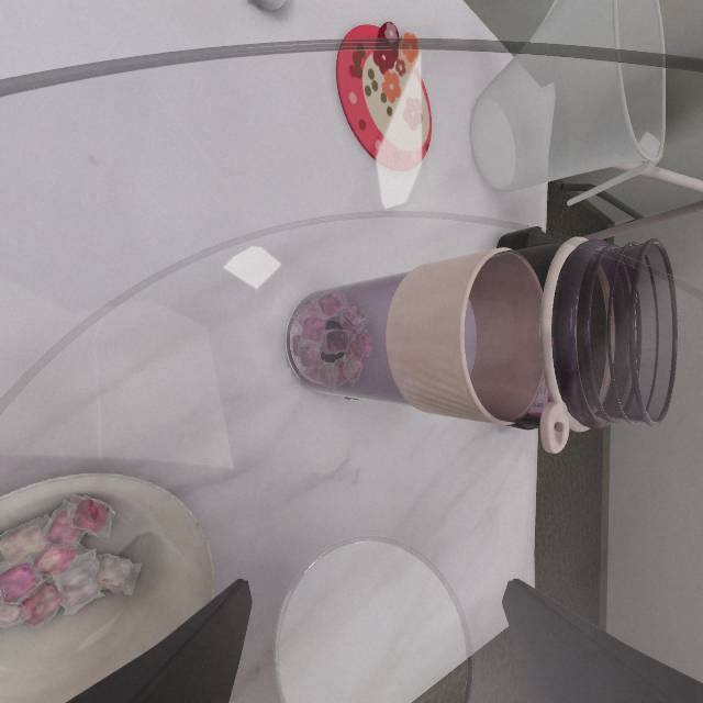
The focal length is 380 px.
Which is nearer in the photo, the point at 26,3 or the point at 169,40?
the point at 26,3

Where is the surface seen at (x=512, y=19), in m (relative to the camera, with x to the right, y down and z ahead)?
(0.555, -1.147, 1.320)

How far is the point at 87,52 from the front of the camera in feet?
0.63

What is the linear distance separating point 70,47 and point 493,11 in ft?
5.30

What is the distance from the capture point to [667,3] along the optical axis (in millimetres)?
1245

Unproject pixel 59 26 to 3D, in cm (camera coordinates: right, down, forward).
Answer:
(-14.2, -15.8, 18.6)

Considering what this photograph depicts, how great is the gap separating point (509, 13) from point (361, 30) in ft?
4.70

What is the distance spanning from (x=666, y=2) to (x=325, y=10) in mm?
1660

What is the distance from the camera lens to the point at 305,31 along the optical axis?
27.7cm

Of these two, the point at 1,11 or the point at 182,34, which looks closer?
the point at 1,11

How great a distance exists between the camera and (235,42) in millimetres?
243

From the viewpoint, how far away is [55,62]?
185mm

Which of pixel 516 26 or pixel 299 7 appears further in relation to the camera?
pixel 516 26

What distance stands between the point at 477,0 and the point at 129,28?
1534mm

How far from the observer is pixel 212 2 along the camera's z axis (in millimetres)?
234

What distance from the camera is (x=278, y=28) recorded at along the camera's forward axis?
263 mm

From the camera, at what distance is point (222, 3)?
237 millimetres

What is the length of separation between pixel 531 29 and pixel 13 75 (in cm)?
174.8

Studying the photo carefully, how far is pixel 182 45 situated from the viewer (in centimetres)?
22.3

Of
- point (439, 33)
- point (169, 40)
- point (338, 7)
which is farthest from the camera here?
point (439, 33)

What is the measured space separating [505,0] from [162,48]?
155.4 centimetres

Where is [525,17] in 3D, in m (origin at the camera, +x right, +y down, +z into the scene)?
(0.596, -1.146, 1.310)

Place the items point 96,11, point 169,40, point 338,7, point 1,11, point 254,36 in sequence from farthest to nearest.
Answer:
point 338,7 > point 254,36 > point 169,40 > point 96,11 > point 1,11
